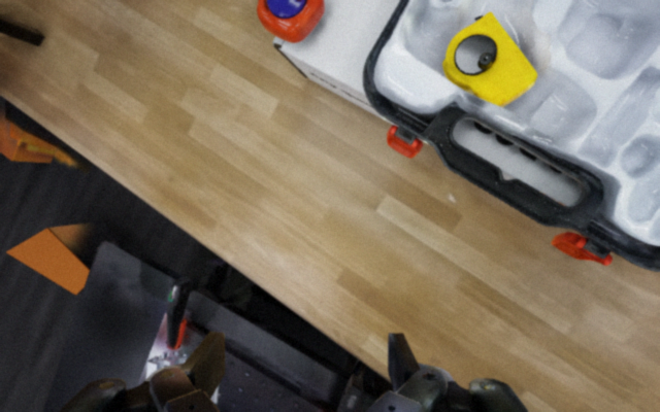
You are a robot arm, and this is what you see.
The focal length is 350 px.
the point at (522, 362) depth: 0.415 m
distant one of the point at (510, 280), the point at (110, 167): The point at (110, 167)
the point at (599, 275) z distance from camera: 0.391 m
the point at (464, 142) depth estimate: 0.310 m
